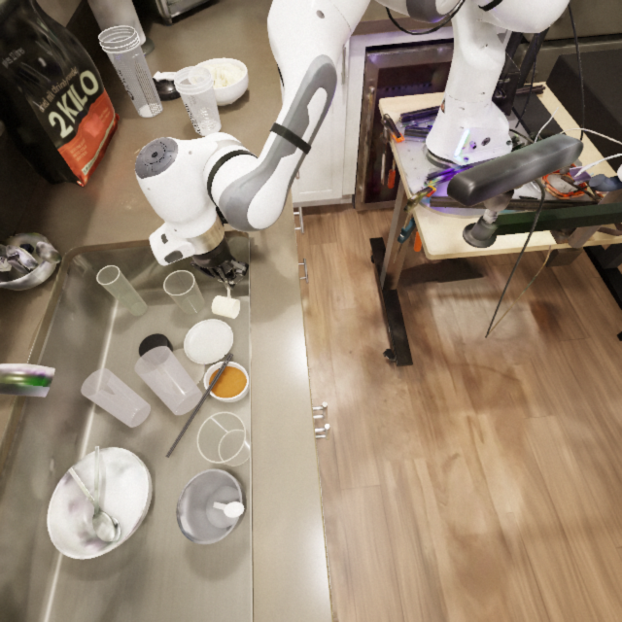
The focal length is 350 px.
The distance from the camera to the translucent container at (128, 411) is 0.70 m.
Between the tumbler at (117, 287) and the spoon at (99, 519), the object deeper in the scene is the tumbler.
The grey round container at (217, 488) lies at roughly 0.66 m from the camera.
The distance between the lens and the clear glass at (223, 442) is 0.70 m.
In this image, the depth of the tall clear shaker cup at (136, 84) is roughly 0.91 m.
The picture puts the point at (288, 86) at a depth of 0.46 m.
